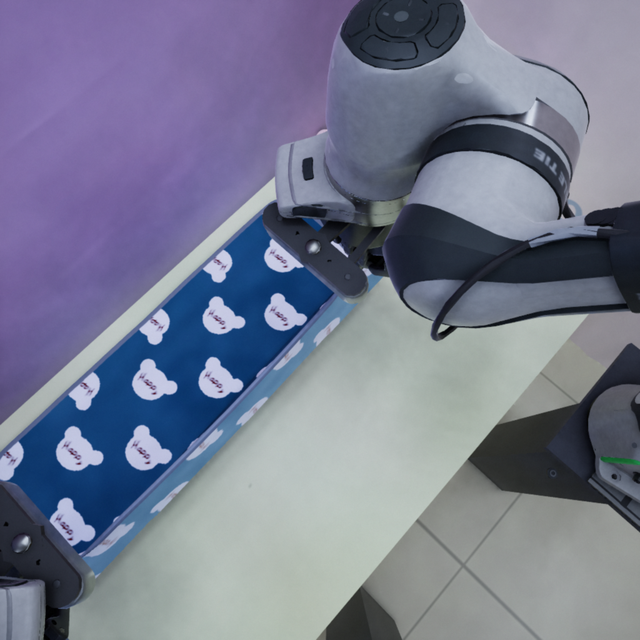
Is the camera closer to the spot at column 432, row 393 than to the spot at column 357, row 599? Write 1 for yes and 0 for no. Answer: 1
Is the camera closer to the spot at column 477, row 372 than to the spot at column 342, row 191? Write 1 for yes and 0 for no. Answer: 0
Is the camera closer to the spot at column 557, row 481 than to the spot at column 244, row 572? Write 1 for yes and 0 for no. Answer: 0
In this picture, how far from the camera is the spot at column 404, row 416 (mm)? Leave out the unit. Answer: 780
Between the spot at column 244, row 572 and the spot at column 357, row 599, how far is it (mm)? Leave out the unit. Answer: 670
